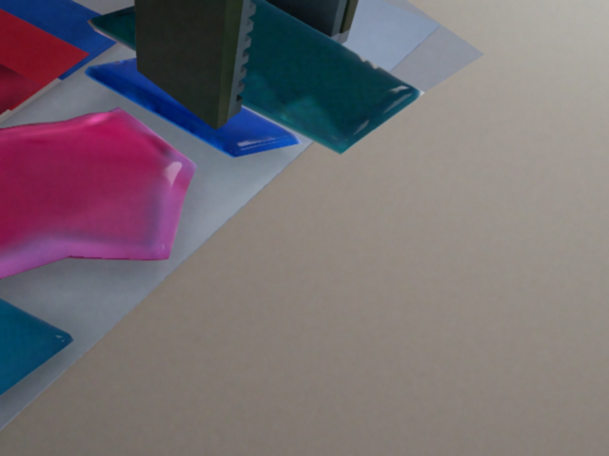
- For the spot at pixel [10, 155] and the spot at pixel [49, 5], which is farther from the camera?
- the spot at pixel [49, 5]
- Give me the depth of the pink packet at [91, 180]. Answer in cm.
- 23.4 centimeters
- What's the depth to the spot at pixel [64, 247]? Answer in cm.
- 22.5 centimeters
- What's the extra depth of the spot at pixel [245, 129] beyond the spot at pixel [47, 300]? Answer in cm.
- 3.4 centimeters
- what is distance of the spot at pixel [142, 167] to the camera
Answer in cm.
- 24.0 centimeters
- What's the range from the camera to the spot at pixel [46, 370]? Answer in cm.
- 20.8 centimeters
